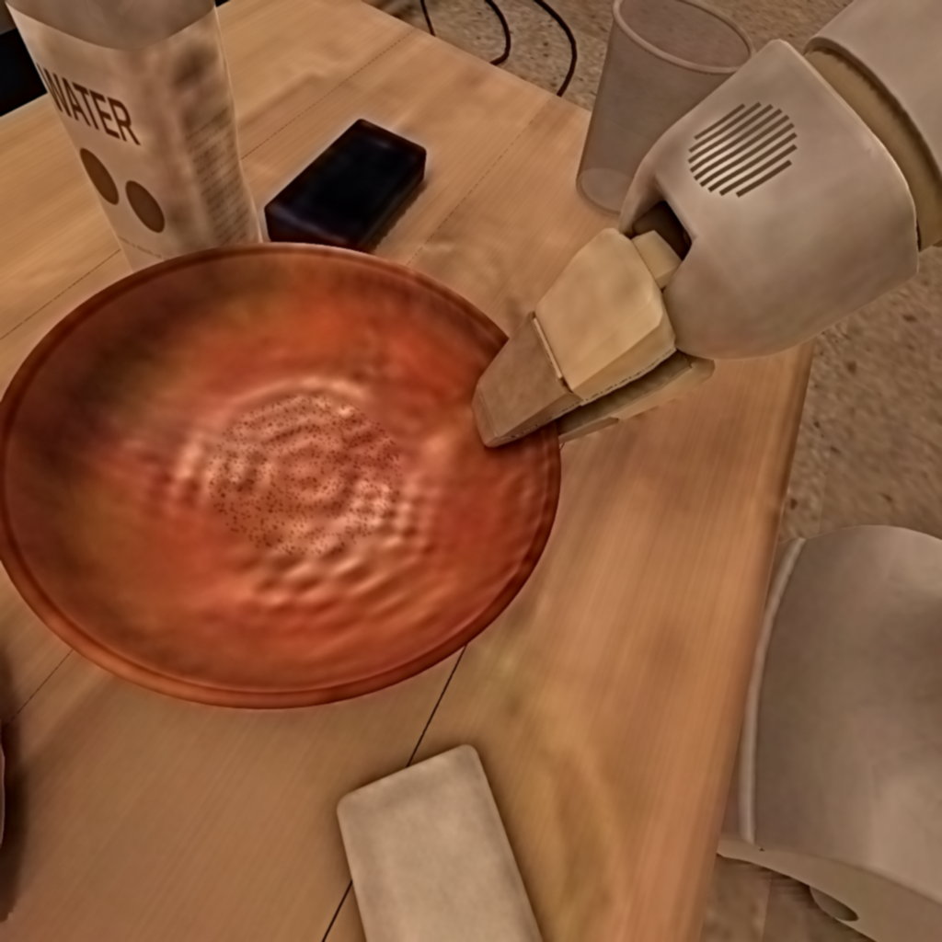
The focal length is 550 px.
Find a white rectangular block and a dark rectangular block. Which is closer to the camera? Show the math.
White rectangular block: pixel (409, 874), depth: about 21.6 cm
Dark rectangular block: pixel (353, 209), depth: about 37.8 cm
Compare the depths: 21.6 < 37.8
Answer: white rectangular block
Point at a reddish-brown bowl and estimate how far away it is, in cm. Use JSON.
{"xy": [242, 419], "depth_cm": 26.1}
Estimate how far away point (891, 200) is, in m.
0.152
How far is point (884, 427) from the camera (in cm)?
107.0
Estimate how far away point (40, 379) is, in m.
0.212
